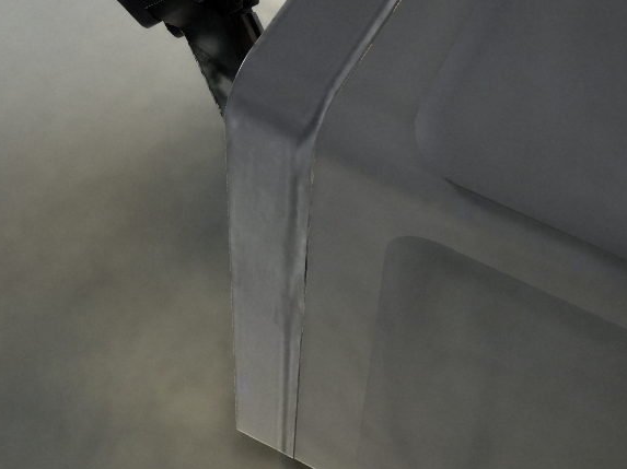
Q1. Order the spot at pixel column 182, row 342 and the spot at pixel column 512, row 435 by distance to the camera: which is closest?
A1. The spot at pixel column 512, row 435

Q2. Order the spot at pixel column 188, row 443 and the spot at pixel column 509, row 162 by distance to the camera: which is closest?
A2. The spot at pixel column 509, row 162

Q3. Order the spot at pixel column 202, row 189 and the spot at pixel column 593, row 391 by distance to the camera: which is closest?
A3. The spot at pixel column 593, row 391

